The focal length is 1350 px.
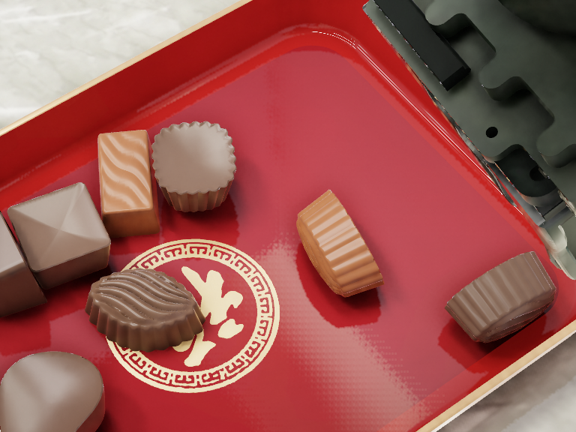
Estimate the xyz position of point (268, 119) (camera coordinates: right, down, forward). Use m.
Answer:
(-0.007, -0.034, 0.474)

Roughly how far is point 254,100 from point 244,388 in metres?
0.113

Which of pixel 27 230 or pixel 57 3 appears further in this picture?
pixel 57 3

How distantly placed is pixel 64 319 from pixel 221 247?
5.6cm

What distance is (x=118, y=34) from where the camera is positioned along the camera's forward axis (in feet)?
1.639

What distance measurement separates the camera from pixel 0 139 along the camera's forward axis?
0.446 metres

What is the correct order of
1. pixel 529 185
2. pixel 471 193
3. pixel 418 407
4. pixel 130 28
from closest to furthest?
1. pixel 529 185
2. pixel 418 407
3. pixel 471 193
4. pixel 130 28

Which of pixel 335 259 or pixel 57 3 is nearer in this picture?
pixel 335 259

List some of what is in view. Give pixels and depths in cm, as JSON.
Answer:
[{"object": "dark chocolate", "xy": [521, 284], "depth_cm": 41.4}, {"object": "square chocolate", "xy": [73, 243], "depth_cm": 42.8}, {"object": "brown rectangular chocolate", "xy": [127, 195], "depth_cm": 43.9}, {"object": "brown oblong chocolate", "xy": [321, 228], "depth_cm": 42.4}]

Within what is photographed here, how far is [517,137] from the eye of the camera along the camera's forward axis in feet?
0.871

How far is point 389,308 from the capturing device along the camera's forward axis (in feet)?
1.416

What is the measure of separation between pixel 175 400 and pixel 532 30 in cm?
19.2

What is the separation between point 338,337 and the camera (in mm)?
426

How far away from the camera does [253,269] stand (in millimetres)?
439

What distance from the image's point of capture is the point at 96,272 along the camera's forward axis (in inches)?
17.26

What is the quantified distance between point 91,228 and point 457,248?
119 mm

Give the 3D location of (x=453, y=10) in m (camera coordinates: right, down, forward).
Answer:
(0.034, -0.042, 0.276)

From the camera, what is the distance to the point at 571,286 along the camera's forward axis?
437 millimetres
